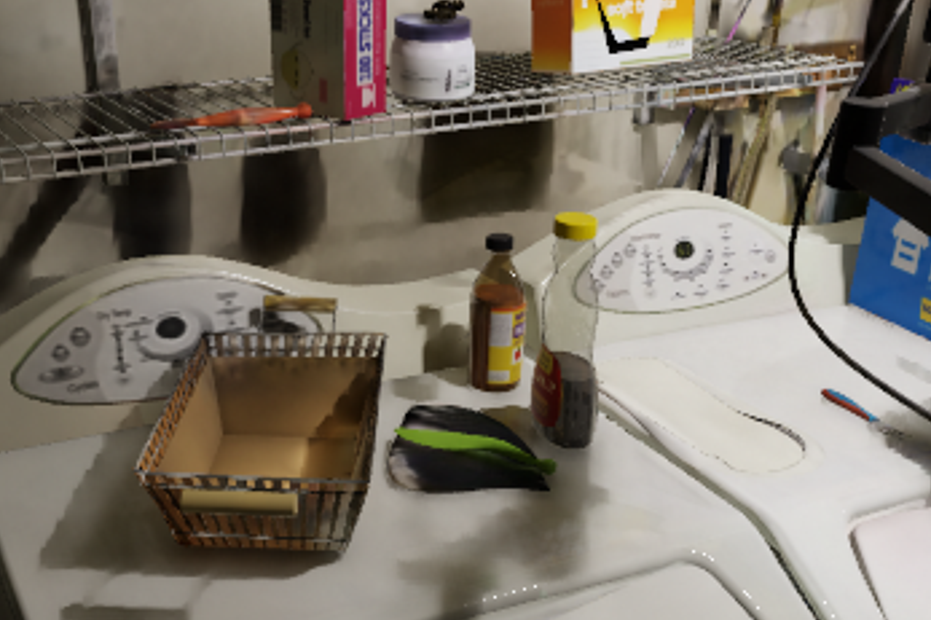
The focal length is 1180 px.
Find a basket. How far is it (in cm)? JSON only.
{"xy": [285, 430], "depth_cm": 128.3}
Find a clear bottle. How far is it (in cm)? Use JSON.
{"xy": [567, 331], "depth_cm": 121.5}
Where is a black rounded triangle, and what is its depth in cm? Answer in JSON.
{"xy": [430, 471], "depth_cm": 120.7}
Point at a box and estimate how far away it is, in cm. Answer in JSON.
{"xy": [315, 14], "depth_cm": 125.6}
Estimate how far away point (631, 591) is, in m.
1.066
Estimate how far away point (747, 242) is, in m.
1.610
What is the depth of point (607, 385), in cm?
140.6
